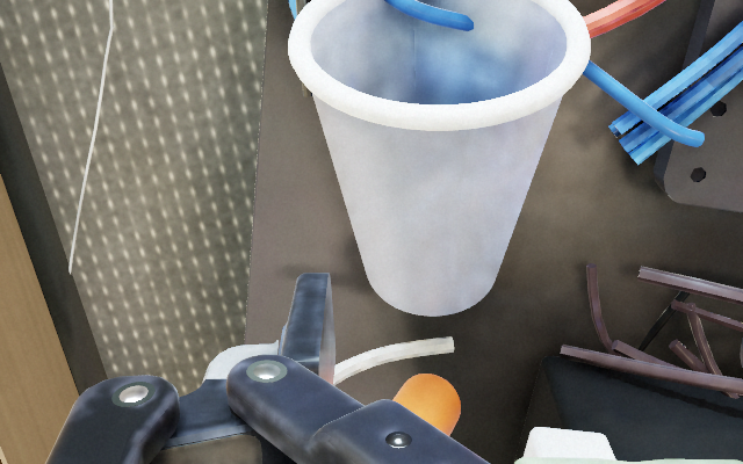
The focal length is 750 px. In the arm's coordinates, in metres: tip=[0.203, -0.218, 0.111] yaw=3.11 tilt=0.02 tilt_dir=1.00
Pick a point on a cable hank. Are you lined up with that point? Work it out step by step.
Cable hank: at (702, 88)
Spot straight below the gripper: (495, 199)
Gap right in the image ≈ 0.077 m
Gap up in the image ≈ 0.023 m
Image right, in the arm's axes = (cos(yaw), sin(yaw)) = (cos(3.11), sin(3.11)) = (-1.000, 0.032)
Image up, in the arm's axes = (-sin(yaw), cos(yaw)) = (-0.032, -1.000)
Move = gap right × image right + gap up × image up = 0.077 × (-1.000, 0.032) + 0.023 × (-0.032, -1.000) = (-0.078, -0.021) m
New position = tip + move = (0.203, -0.218) + (-0.078, -0.021) = (0.125, -0.239) m
Length of the move = √((-0.078)² + (-0.021)²) = 0.081 m
Lined up (within 0.02 m)? 0.081 ≥ 0.02, so no
